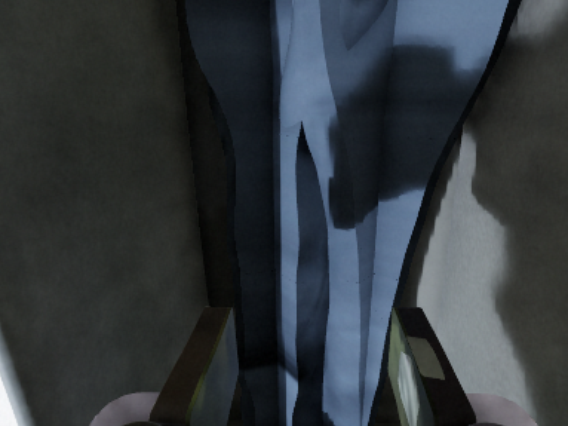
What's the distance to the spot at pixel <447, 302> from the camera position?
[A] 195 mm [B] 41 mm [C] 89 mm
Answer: [A] 195 mm
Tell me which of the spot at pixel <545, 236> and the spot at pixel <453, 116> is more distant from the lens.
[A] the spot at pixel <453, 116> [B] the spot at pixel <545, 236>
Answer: [A] the spot at pixel <453, 116>
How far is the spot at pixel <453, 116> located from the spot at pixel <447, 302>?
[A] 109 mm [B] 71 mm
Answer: [A] 109 mm
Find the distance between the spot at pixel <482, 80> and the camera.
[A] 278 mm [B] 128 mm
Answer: [B] 128 mm
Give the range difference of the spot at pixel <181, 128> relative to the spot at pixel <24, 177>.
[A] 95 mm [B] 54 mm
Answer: [A] 95 mm
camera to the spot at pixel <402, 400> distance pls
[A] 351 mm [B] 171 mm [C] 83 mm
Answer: [C] 83 mm
